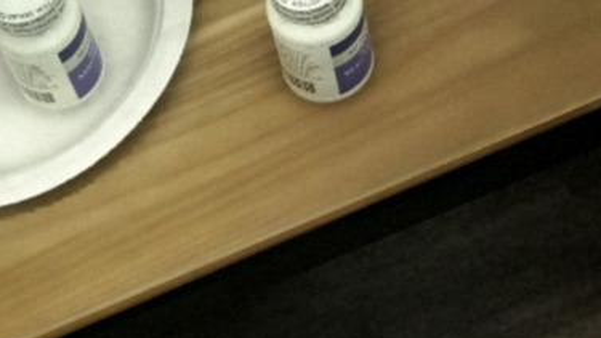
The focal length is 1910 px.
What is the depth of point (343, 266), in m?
2.100
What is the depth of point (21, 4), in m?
0.926
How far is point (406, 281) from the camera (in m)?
2.077
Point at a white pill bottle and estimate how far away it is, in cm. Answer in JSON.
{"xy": [345, 48], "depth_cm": 92.4}
